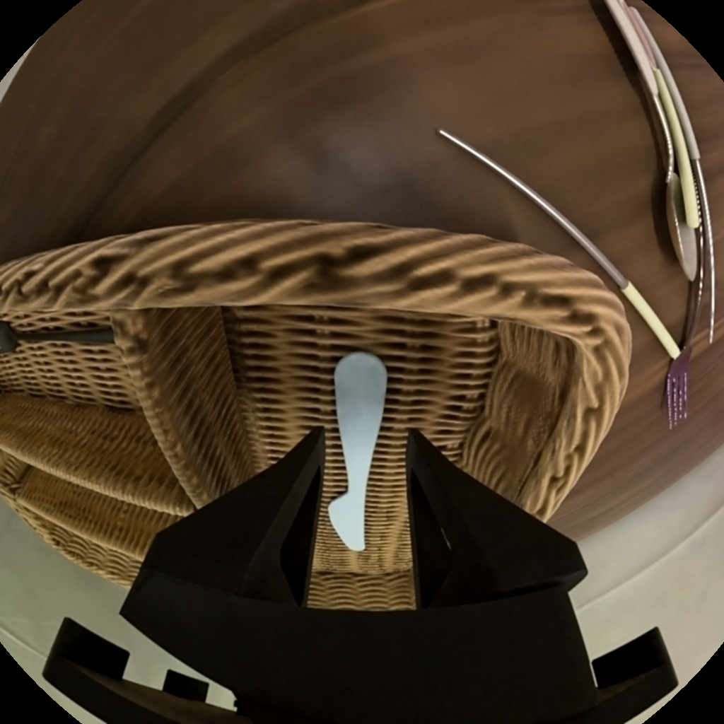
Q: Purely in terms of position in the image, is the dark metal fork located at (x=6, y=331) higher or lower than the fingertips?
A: higher
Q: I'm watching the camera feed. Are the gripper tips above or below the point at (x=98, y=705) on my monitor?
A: above
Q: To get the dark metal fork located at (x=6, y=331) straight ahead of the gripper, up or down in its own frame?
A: up
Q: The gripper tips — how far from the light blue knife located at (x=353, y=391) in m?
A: about 0.022m
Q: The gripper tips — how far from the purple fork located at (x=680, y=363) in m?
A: about 0.209m
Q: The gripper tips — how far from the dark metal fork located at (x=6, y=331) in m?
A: about 0.248m
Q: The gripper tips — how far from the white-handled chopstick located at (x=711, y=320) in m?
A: about 0.207m
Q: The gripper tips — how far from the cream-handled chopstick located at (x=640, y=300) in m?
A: about 0.146m
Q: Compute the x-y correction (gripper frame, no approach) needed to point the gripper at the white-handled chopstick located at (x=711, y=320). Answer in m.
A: right by 0.199m; up by 0.054m
